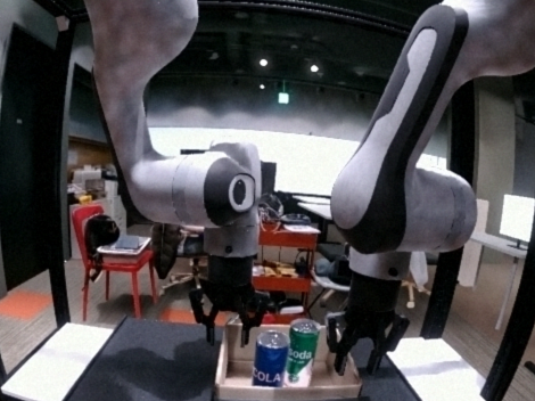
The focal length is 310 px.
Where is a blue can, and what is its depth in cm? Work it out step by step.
Pixel: (265, 375)
Opposite edges: (253, 357), (286, 361)
Size in pixels = sqrt((286 - 253)^2 + (361 - 357)^2) = 33 px
Actual size ≈ 5.0 cm
Distance from the camera = focal length * actual size / size in pixels = 310 * 5.0 / 33 = 47.0 cm
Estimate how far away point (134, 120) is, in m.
0.356
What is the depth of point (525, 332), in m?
0.385
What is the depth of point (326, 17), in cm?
54.0
